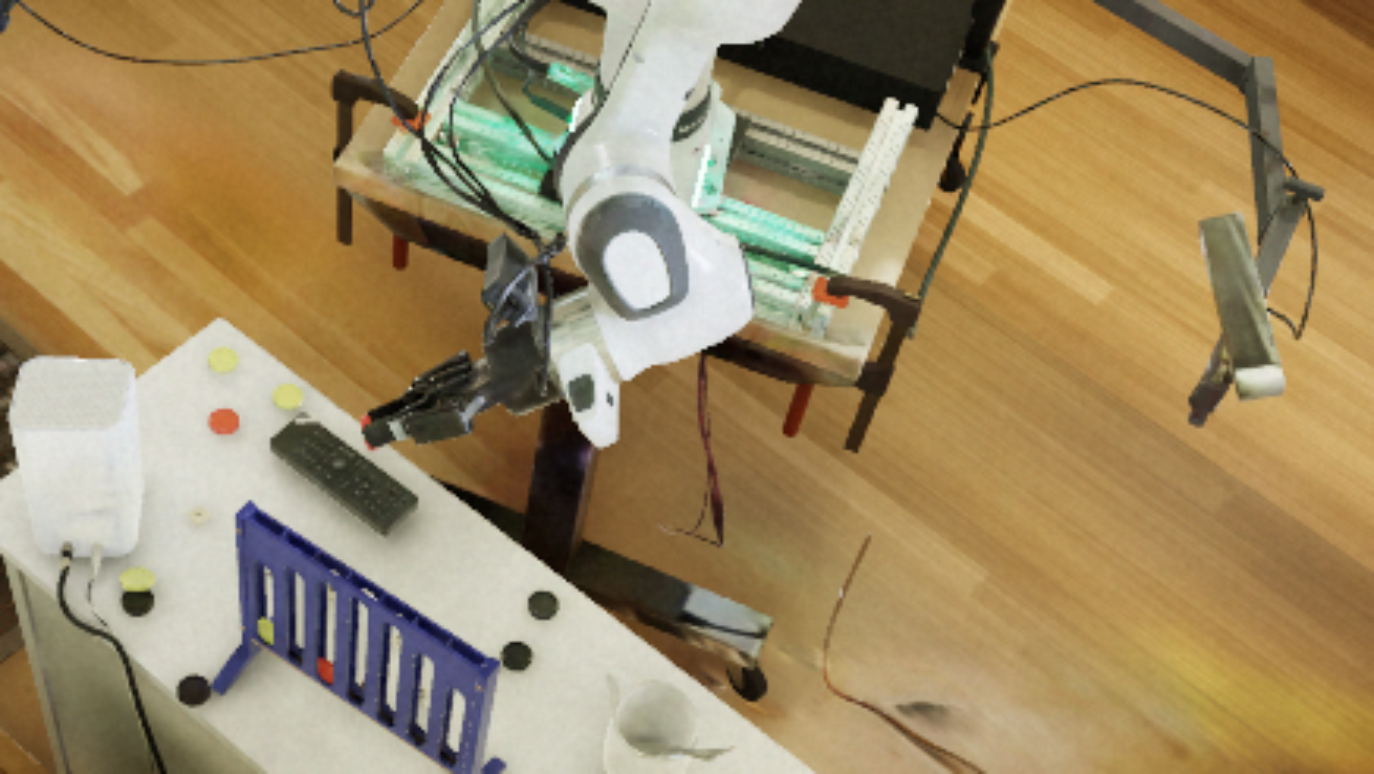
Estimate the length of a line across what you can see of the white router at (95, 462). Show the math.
Actual size ≈ 11.5 cm
Opposite edges: (19, 469), (140, 459)
Size in pixels = √((140 − 19)² + (469 − 459)²) = 121 px
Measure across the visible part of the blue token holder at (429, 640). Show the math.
Actual size ≈ 29.2 cm
Opposite edges: (239, 595), (500, 773)
Size in pixels = √((500 − 239)² + (773 − 595)²) = 316 px
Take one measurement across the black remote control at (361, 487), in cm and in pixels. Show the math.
Actual size ≈ 16.6 cm
Opposite edges: (281, 428), (405, 520)
Size in pixels = √((405 − 281)² + (520 − 428)²) = 154 px
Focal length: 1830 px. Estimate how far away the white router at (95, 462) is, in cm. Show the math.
Depth = focal length × actual size / size in pixels = 1830 × 11.5 / 121 = 173.9 cm
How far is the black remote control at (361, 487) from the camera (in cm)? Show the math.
Depth = focal length × actual size / size in pixels = 1830 × 16.6 / 154 = 197.3 cm
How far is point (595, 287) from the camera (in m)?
1.492
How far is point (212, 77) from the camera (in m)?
3.065
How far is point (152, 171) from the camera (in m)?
2.935
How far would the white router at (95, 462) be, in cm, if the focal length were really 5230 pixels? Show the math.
Depth = focal length × actual size / size in pixels = 5230 × 11.5 / 121 = 497.1 cm
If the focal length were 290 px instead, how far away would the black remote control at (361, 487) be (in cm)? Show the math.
Depth = focal length × actual size / size in pixels = 290 × 16.6 / 154 = 31.3 cm
